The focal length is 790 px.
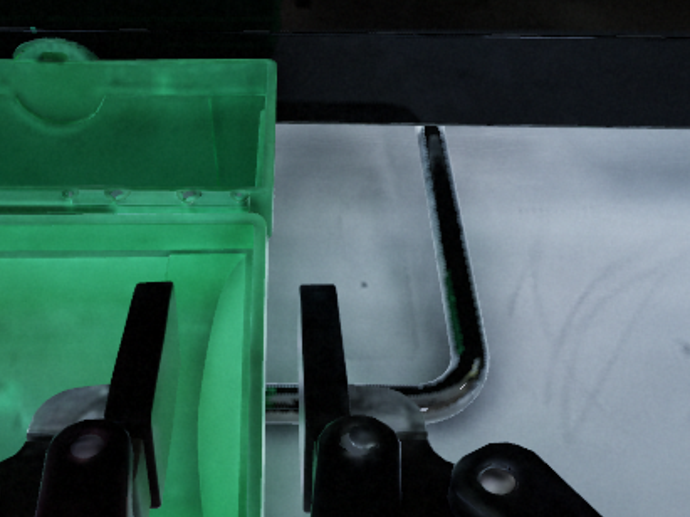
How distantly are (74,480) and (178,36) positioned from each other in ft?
0.565

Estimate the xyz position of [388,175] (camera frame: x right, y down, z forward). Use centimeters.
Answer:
(1.7, -3.3, 31.0)

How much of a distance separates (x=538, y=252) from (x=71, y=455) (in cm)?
19.9

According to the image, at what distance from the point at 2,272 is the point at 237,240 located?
0.059 meters

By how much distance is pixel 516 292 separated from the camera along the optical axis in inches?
10.05

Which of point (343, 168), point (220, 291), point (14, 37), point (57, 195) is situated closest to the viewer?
point (57, 195)

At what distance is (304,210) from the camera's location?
0.942ft

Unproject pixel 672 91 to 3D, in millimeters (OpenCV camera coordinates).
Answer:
(105, -54, 263)

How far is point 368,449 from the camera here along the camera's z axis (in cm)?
11.1

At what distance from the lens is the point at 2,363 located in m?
0.194

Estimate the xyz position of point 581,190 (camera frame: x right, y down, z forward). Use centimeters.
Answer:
(9.0, -2.6, 30.7)

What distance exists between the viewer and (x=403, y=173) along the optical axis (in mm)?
311

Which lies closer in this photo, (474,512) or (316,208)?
(474,512)

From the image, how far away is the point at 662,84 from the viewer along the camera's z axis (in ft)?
0.856

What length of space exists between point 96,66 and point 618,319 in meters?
0.178

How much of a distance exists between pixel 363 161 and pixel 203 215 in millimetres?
151

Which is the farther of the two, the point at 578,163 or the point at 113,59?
the point at 578,163

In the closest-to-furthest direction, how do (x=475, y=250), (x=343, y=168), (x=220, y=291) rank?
(x=220, y=291), (x=475, y=250), (x=343, y=168)

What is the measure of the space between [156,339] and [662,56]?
0.197 meters

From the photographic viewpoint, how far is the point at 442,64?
25.2 cm

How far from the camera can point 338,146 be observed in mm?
326

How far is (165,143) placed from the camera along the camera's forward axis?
251 mm

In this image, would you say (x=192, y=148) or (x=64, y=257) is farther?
(x=192, y=148)
